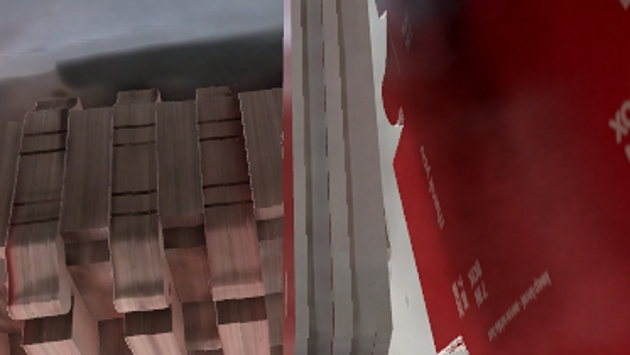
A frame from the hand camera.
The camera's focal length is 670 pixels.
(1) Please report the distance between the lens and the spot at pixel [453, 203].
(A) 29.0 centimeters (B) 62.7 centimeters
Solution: (A) 29.0 centimeters
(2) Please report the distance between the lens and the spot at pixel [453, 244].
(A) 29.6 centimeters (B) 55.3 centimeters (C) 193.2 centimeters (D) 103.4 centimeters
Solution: (A) 29.6 centimeters
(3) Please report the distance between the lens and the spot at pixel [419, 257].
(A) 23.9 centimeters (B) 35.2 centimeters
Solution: (B) 35.2 centimeters
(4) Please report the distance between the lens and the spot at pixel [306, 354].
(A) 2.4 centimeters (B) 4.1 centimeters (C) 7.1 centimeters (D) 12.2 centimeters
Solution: (D) 12.2 centimeters
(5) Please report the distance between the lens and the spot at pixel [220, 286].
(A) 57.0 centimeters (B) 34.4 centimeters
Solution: (A) 57.0 centimeters
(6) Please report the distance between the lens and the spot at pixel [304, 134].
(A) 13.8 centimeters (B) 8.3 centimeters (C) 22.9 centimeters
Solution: (A) 13.8 centimeters
